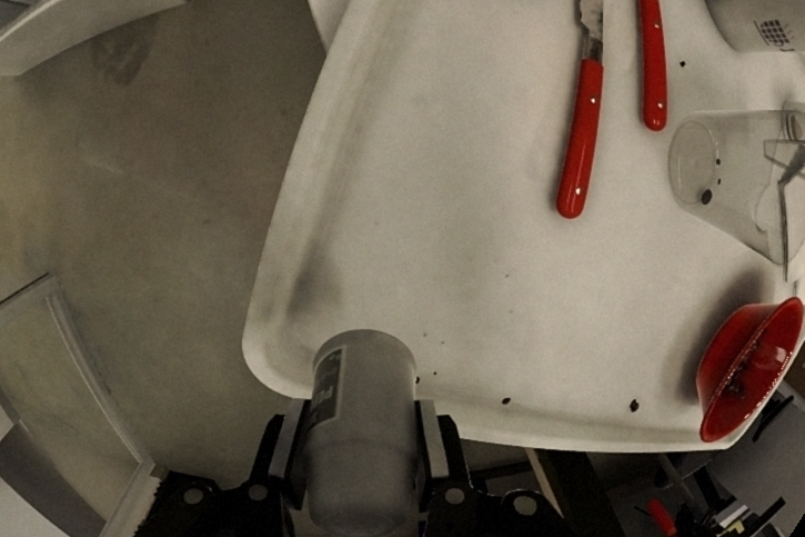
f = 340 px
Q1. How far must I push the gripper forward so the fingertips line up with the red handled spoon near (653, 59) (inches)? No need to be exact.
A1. 3 in

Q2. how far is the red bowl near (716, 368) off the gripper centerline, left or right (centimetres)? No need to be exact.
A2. right by 29 cm

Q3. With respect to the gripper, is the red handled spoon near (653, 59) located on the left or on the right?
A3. right

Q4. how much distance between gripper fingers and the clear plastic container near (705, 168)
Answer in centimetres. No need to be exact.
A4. 21 cm

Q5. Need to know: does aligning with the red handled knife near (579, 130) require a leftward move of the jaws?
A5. no

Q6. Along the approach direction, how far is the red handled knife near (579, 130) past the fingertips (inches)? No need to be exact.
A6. 3 in

